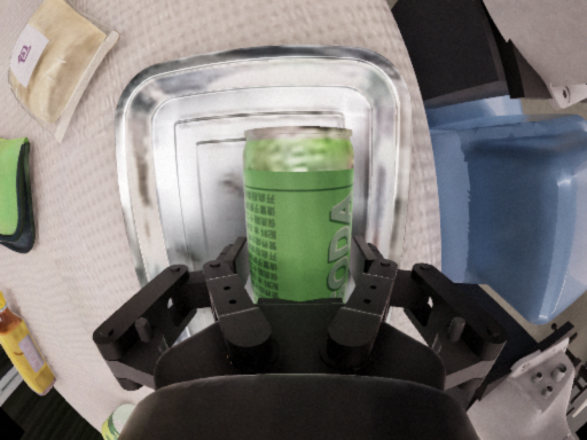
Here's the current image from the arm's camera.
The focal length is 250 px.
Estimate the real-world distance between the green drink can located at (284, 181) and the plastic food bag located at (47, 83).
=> 19 cm.
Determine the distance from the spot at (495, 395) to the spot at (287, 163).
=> 40 cm.
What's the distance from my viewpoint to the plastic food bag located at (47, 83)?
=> 10 cm.
